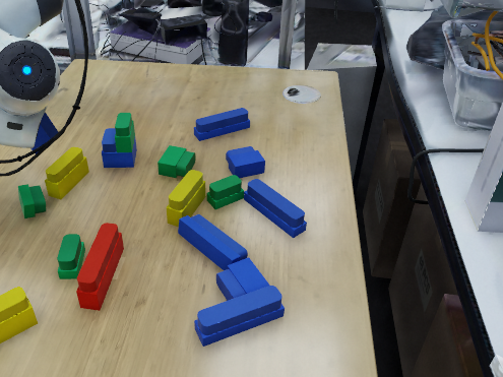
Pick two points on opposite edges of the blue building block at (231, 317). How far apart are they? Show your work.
Actual size ~ 12.9 cm
Endpoints: (195, 331), (281, 298)
Apparent size = sqrt((281 - 195)**2 + (331 - 298)**2) = 92 px
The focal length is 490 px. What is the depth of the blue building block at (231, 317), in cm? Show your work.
Depth = focal length * actual size / apparent size = 490 * 12.9 / 92 = 68.7 cm
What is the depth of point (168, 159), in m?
0.985
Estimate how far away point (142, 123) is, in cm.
115.9
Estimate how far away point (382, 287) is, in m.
1.670
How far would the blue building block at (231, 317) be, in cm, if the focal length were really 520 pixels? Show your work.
Depth = focal length * actual size / apparent size = 520 * 12.9 / 92 = 72.9 cm
